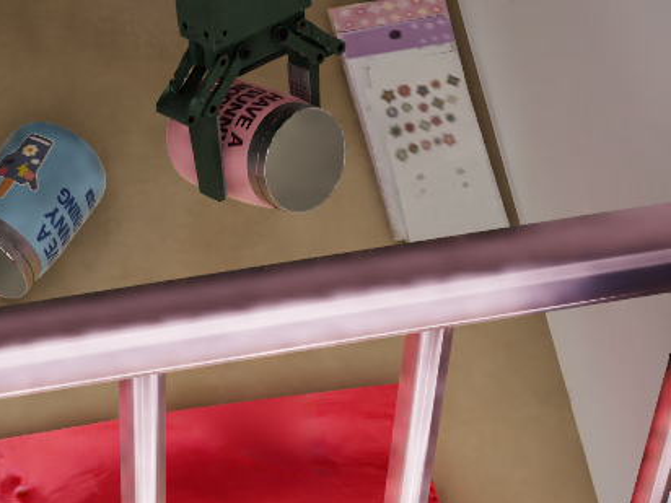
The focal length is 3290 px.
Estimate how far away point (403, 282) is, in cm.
143.4
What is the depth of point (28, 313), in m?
1.426
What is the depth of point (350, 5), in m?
2.613
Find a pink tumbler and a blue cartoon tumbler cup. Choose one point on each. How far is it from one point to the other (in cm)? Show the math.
Pink tumbler: pixel (292, 147), depth ≈ 240.5 cm
Blue cartoon tumbler cup: pixel (35, 171), depth ≈ 244.2 cm
Gap in the image plane ≈ 19.0 cm
Depth gap = 244.2 − 240.5 = 3.7 cm
Straight-line distance = √(gap in the image plane² + depth gap²) = √(19.0² + 3.7²) = 19.4 cm
